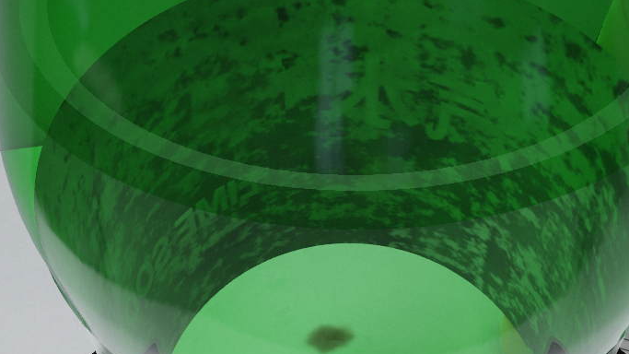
<question>Please tell me the depth of the spot at pixel [45, 304] as seen from the camera. Reply in plain English.</question>
<answer>About 252 mm.</answer>
<question>what depth is the spot at pixel [20, 262] at
Reply in plain English.</question>
<answer>It's roughly 263 mm from the lens.</answer>
<question>Camera-to-spot at pixel [17, 260] range? Reply in plain English.</question>
<answer>Around 264 mm.</answer>
<question>how about the spot at pixel [52, 305], is it farther than 200 mm from the camera</question>
<answer>yes</answer>
<question>How far is the spot at pixel [52, 305] from the spot at pixel [20, 262]? Reply in plain English.</question>
<answer>Around 24 mm, point to point.</answer>
